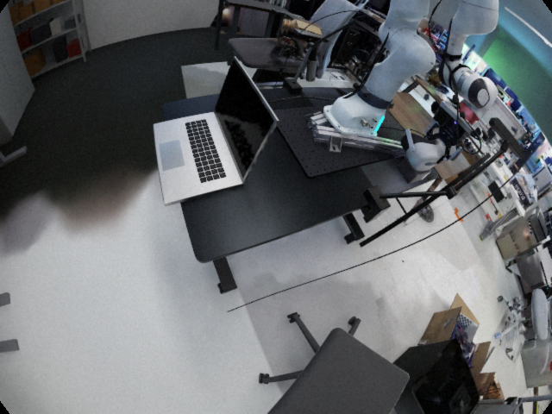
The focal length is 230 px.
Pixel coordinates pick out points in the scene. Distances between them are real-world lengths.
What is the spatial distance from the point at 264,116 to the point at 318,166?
0.268 meters

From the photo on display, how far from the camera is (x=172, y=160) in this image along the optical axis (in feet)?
1.916

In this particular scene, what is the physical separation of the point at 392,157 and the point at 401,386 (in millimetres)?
885

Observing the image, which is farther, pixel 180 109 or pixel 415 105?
pixel 415 105

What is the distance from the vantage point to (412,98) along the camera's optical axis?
1.218m

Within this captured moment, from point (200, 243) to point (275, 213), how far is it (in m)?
0.200

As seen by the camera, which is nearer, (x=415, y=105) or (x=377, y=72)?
(x=377, y=72)

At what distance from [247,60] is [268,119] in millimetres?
1133

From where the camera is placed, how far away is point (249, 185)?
613mm

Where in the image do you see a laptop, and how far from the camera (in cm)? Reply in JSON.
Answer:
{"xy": [189, 173], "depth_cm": 57.5}

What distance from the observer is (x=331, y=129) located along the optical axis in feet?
2.364

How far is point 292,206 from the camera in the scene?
1.990 feet

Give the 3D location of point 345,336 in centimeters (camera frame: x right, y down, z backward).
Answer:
(23.4, 43.7, -67.5)

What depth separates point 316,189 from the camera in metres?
0.651

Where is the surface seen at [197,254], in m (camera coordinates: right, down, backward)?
(-0.177, 0.107, -0.493)

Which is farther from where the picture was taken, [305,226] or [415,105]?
[415,105]

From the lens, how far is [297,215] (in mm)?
596

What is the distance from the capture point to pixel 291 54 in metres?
1.410
